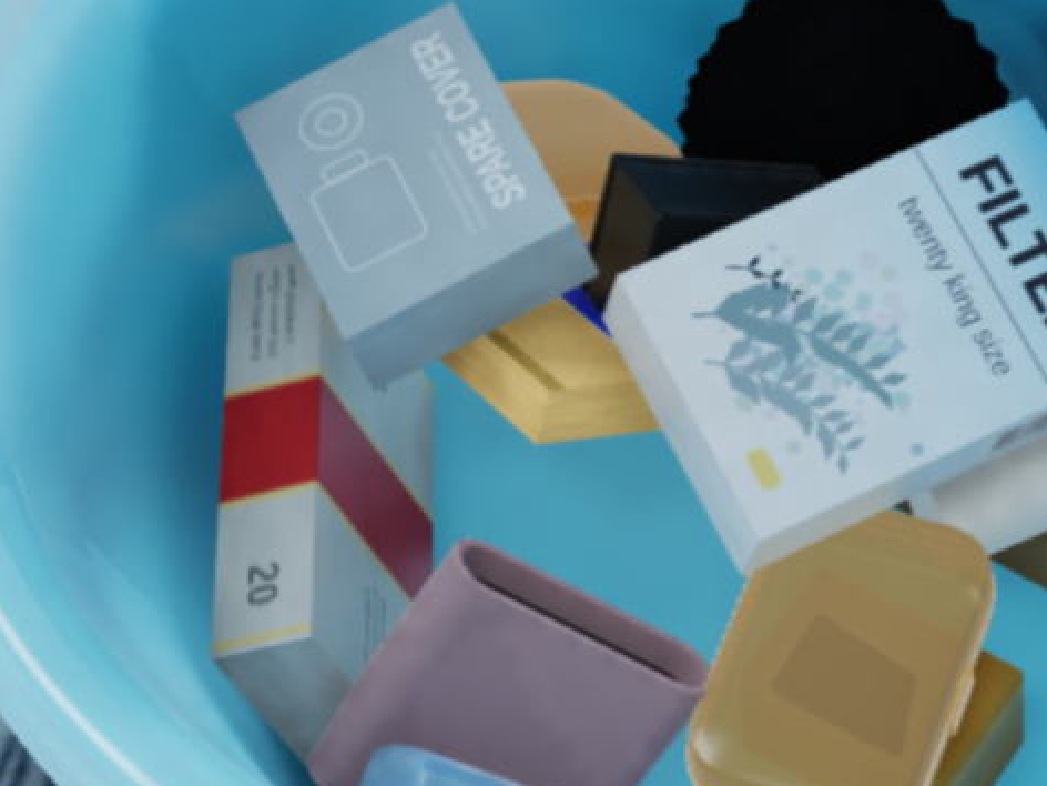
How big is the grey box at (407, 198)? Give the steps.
Physical span ≈ 4.7 cm
Endpoints: (302, 253), (527, 137)
Apparent span = √((527 - 302)² + (253 - 137)²) = 253 px
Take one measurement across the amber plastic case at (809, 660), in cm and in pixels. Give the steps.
Physical span ≈ 4.5 cm
Endpoints: (727, 628), (960, 719)
Apparent span = √((960 - 727)² + (719 - 628)²) = 250 px
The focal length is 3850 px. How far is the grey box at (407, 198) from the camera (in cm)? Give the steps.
Depth = focal length × physical span / apparent span = 3850 × 4.7 / 253 = 71.5 cm
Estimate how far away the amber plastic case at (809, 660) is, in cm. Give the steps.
Depth = focal length × physical span / apparent span = 3850 × 4.5 / 250 = 69.3 cm
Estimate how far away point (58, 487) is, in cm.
65.7
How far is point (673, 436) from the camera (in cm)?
70.4
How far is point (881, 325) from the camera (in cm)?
70.1
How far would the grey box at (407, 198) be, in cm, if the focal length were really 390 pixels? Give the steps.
Depth = focal length × physical span / apparent span = 390 × 4.7 / 253 = 7.2 cm
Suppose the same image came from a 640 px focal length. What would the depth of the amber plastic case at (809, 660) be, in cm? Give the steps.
Depth = focal length × physical span / apparent span = 640 × 4.5 / 250 = 11.5 cm
